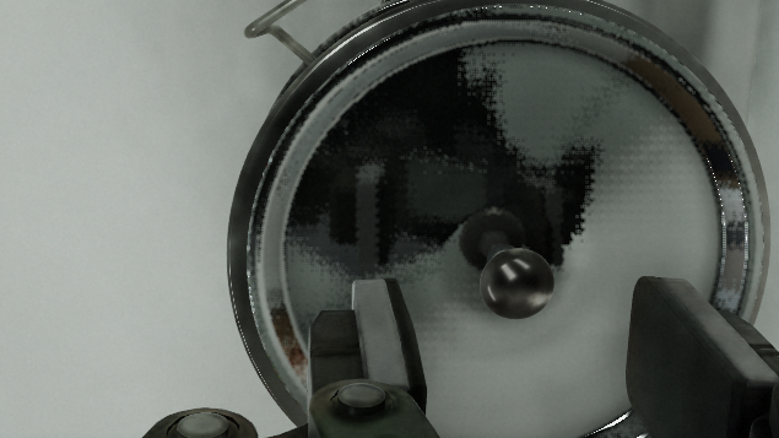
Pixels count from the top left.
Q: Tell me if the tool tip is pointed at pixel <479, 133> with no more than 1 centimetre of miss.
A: no
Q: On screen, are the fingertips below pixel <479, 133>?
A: Yes.
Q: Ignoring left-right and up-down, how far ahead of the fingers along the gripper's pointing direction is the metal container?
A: Along the gripper's pointing direction, the metal container lies ahead of the fingertips by 3 centimetres.
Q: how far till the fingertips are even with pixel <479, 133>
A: Looking down the gripper's axis, the fingertips are behind pixel <479, 133> by 3 centimetres.
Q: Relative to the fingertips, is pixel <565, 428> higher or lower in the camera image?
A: In the camera image, pixel <565, 428> appears lower than the fingertips.
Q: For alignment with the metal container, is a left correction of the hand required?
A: yes
